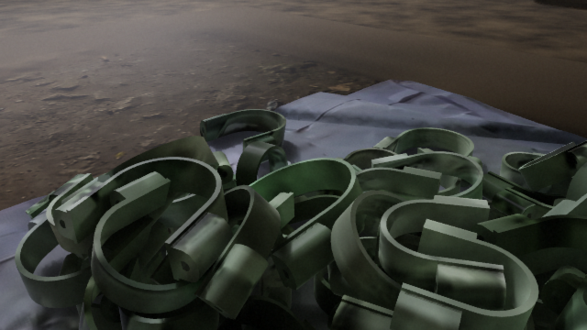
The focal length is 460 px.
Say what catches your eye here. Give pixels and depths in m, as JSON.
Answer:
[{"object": "green clip", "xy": [128, 204], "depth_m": 0.256}]

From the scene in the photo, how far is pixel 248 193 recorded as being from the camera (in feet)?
0.906

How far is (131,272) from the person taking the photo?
0.873ft

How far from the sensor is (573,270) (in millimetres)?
253

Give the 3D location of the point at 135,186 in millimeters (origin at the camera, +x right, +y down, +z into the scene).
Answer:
(-91, 12, 268)

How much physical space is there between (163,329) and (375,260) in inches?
4.81

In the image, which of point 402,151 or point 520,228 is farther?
point 402,151

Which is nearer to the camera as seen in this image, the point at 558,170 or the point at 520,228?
the point at 520,228

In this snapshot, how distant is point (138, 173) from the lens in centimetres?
29.0

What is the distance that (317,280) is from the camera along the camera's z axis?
0.962ft

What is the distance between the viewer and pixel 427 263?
215mm

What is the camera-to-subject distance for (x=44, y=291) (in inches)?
10.61

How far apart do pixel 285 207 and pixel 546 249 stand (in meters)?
0.169

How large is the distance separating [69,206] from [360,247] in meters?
0.160

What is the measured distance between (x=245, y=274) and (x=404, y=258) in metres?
0.076

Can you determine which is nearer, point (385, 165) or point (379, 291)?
point (379, 291)

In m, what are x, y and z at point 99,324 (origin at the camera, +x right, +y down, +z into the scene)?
(-0.117, 0.096, 0.281)

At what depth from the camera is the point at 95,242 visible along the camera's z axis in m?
0.228
